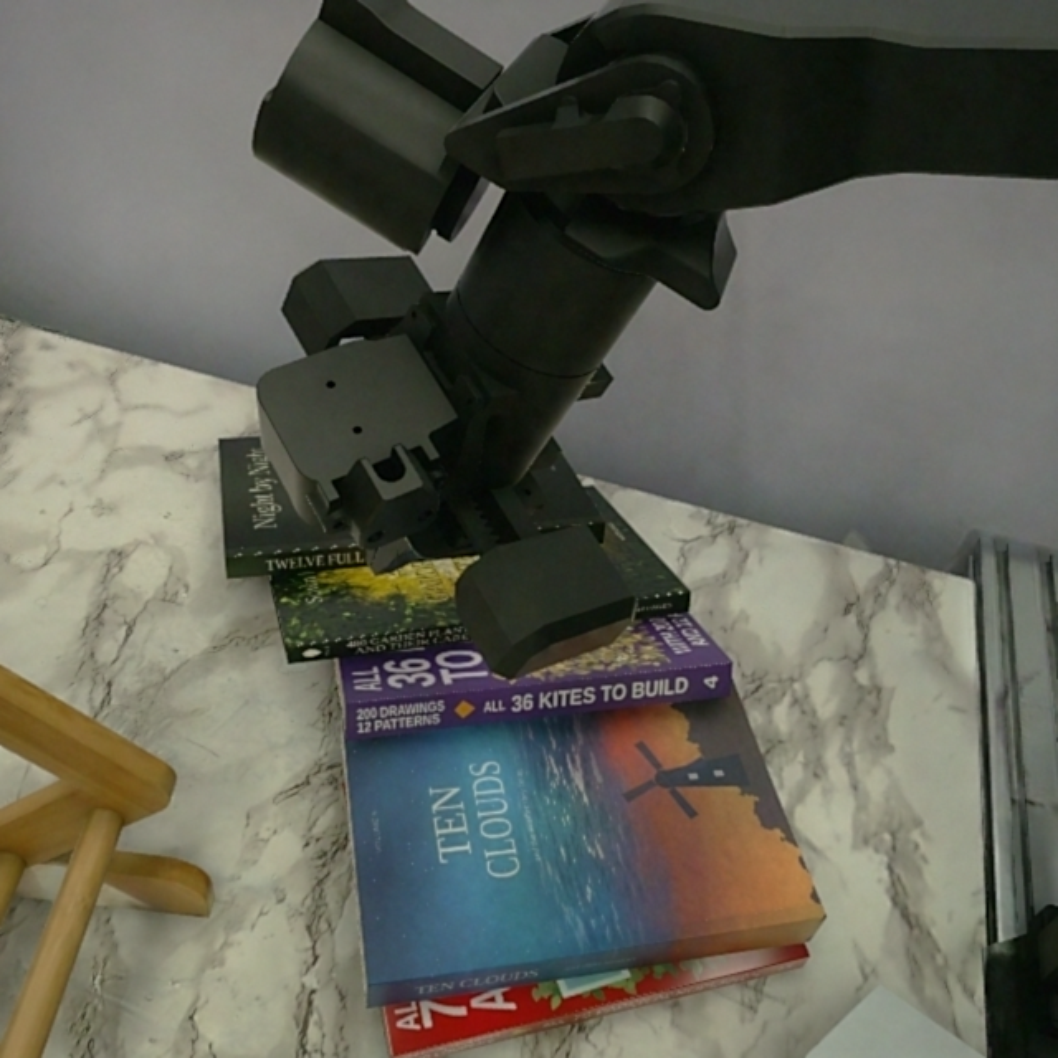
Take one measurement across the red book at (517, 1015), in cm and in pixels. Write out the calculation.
Actual size ≈ 17.6 cm
Endpoints: (383, 1036), (755, 979)
Size in the image = sqrt((755 - 383)^2 + (1036 - 979)^2) = 376 px
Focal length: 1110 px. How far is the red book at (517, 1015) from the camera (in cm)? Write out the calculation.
Distance = focal length * actual size / size in the image = 1110 * 17.6 / 376 = 52.0 cm
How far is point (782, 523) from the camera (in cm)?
80.2
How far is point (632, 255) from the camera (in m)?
0.331
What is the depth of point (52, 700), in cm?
41.0
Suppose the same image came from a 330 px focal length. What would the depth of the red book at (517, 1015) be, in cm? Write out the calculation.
Distance = focal length * actual size / size in the image = 330 * 17.6 / 376 = 15.4 cm
